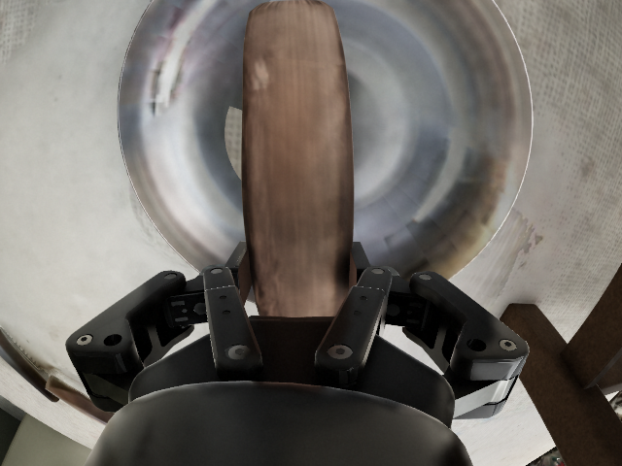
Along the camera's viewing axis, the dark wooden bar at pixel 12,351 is 32 cm out.
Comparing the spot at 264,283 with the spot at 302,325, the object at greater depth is the spot at 264,283.
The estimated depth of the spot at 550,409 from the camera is 18 cm.
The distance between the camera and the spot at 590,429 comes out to 13 cm.
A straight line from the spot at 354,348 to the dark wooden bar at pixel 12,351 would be 59 cm long.
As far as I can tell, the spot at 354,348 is 7 cm from the camera.
